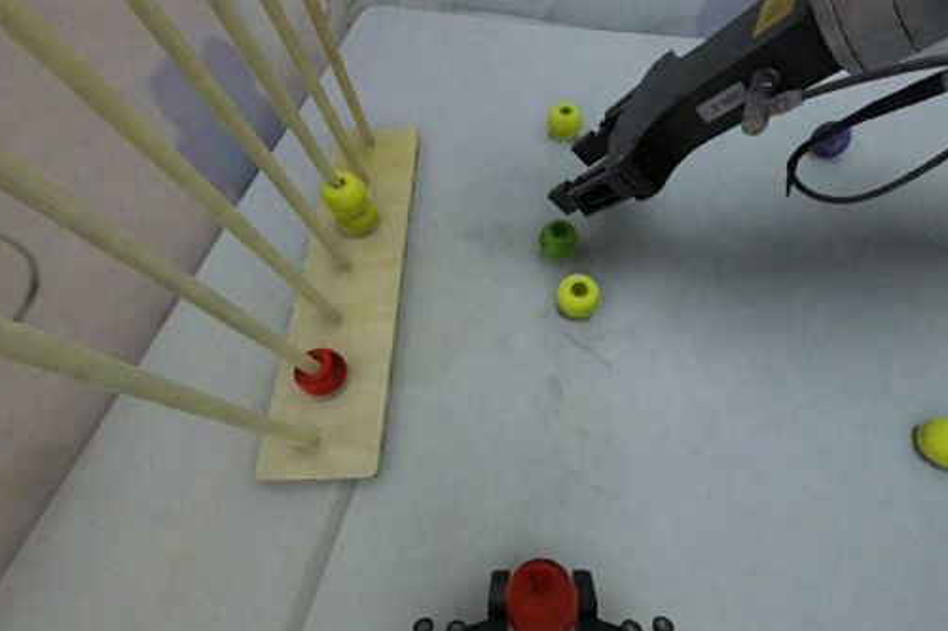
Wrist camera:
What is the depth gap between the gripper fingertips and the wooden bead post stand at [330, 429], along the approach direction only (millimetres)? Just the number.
73
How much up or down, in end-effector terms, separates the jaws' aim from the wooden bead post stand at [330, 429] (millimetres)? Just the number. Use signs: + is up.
43
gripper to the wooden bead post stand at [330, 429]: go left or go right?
left
